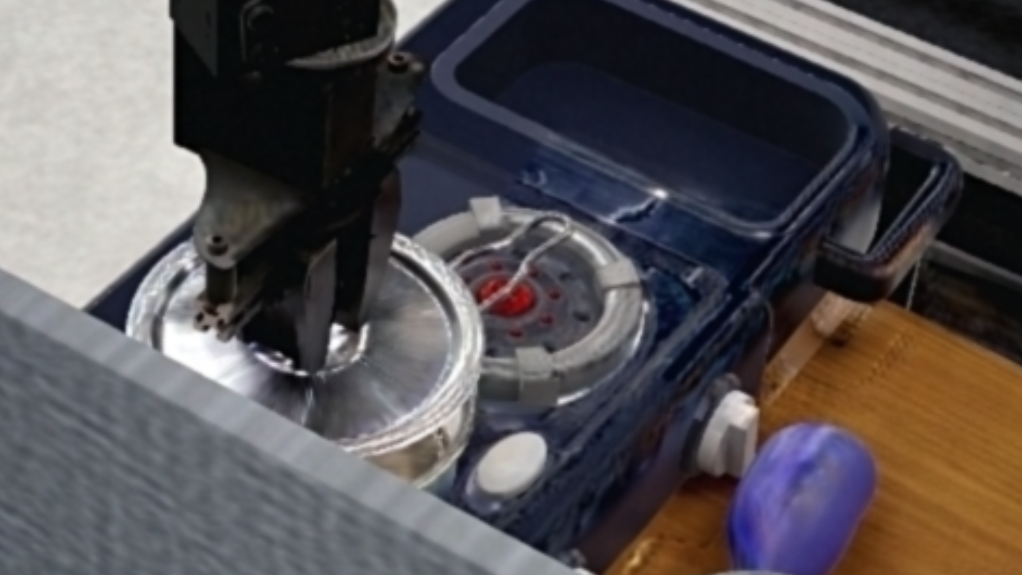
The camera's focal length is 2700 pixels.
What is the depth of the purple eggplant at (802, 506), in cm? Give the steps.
True span: about 3.8 cm
Endpoints: (743, 475), (852, 534)
Apparent span = sqrt((852 - 743)^2 + (534 - 475)^2) = 124 px
Depth = focal length * true span / apparent span = 2700 * 3.8 / 124 = 82.7 cm
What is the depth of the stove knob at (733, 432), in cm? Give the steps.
True span: about 2.8 cm
Endpoints: (716, 476), (748, 397)
Apparent span = sqrt((748 - 716)^2 + (476 - 397)^2) = 85 px
Depth = focal length * true span / apparent span = 2700 * 2.8 / 85 = 88.9 cm
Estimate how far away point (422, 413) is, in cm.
74.0
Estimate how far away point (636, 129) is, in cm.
97.9
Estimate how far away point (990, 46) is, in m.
1.118
